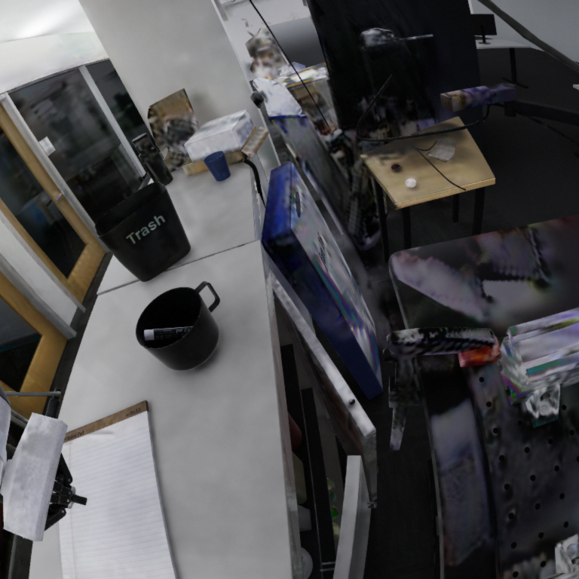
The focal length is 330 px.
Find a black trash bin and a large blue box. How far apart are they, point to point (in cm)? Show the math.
Black trash bin: at (139, 222), depth ≈ 66.4 cm
Large blue box: at (296, 236), depth ≈ 79.3 cm
Gap across the image ≈ 35.6 cm
Depth gap = 79.3 − 66.4 = 12.9 cm
Total distance = √(gap across the image² + depth gap²) = √(35.6² + 12.9²) = 37.9 cm
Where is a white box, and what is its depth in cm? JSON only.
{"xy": [223, 133], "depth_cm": 102.0}
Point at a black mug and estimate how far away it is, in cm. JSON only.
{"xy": [168, 352], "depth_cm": 47.4}
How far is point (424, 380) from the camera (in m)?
0.269
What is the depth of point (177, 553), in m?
0.319
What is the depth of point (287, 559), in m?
0.280
